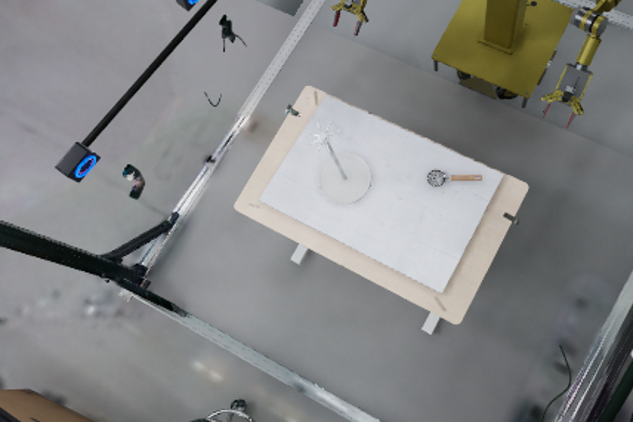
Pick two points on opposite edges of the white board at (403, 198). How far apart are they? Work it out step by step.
Real span ~ 79.1 cm
Opposite edges: (294, 143), (473, 234)
Span in the image = sqrt((473 - 294)**2 + (234 - 143)**2) = 201 px
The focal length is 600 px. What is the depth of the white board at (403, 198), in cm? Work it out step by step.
Distance from the camera = focal length * real span / span in the image = 600 * 79.1 / 201 = 236.1 cm
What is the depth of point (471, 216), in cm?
224.8
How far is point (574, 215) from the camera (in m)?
2.827
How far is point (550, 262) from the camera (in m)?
2.783
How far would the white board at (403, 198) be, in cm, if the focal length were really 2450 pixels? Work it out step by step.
Distance from the camera = focal length * real span / span in the image = 2450 * 79.1 / 201 = 964.2 cm
